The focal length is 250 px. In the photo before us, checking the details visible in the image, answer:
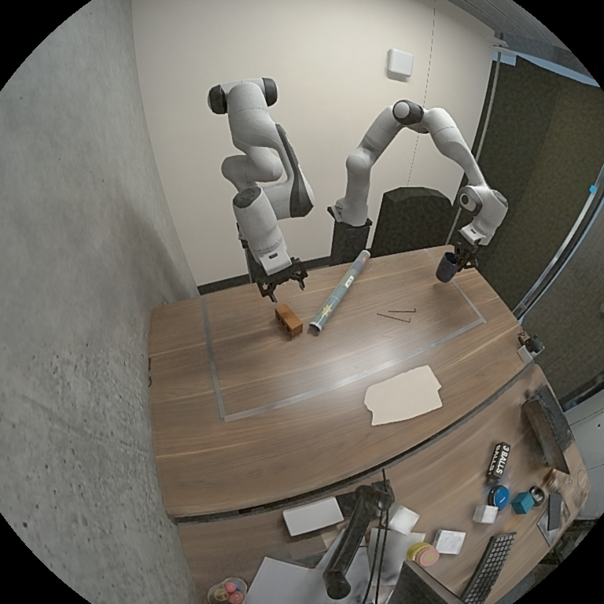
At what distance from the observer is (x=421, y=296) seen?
37.09 inches

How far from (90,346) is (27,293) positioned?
8.38 inches

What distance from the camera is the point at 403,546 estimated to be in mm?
421

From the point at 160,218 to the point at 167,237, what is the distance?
0.425 feet

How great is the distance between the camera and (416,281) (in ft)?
3.258

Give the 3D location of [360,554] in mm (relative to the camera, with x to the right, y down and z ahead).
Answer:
(154, 664, 419)

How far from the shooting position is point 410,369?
74.0cm

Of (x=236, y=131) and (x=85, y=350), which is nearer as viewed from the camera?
(x=85, y=350)

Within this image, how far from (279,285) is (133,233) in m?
0.616

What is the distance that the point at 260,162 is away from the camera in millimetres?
817

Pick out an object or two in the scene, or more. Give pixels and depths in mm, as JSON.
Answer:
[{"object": "orange-brown block", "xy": [289, 317], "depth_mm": 799}, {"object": "blue wrapping paper roll", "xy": [318, 324], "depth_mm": 804}, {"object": "small white cube", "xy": [488, 517], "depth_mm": 398}, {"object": "white box", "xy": [304, 520], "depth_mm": 464}, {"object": "white cloth", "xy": [409, 396], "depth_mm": 676}]

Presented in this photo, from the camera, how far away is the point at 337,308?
894 millimetres

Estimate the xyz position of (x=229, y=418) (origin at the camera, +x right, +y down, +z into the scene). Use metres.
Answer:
(-0.202, 0.324, 0.634)

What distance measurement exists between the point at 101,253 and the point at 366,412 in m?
0.871

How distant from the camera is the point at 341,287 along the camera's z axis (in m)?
0.907

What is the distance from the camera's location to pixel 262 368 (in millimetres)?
740

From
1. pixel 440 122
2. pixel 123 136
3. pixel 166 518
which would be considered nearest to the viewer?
pixel 166 518

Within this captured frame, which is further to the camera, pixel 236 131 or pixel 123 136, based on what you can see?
pixel 123 136
